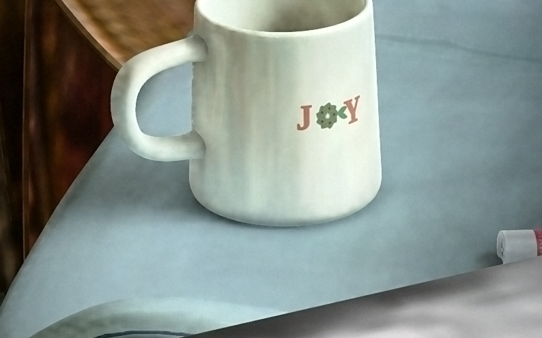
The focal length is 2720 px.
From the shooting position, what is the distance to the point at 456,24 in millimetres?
1516

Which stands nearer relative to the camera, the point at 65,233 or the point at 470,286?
the point at 470,286

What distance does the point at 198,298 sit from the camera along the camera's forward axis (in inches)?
49.24

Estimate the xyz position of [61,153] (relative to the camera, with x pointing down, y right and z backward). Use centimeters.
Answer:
(-1.4, -18.6, -241.6)

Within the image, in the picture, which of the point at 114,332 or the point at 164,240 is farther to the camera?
the point at 164,240

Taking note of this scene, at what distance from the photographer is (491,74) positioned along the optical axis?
1494 millimetres

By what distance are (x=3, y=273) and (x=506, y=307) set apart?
2.044 metres

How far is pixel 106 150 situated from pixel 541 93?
9.41 inches

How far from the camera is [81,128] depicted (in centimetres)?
241.0

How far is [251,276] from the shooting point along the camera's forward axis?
4.210 feet

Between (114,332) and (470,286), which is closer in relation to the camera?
(470,286)

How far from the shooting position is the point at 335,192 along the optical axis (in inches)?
52.88

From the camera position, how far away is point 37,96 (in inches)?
93.31

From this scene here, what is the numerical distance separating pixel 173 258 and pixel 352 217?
0.101 m

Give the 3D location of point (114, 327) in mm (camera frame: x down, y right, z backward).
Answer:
(67, -66, -1151)

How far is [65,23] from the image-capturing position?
7.680 ft

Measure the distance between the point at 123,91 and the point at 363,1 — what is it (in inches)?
5.09
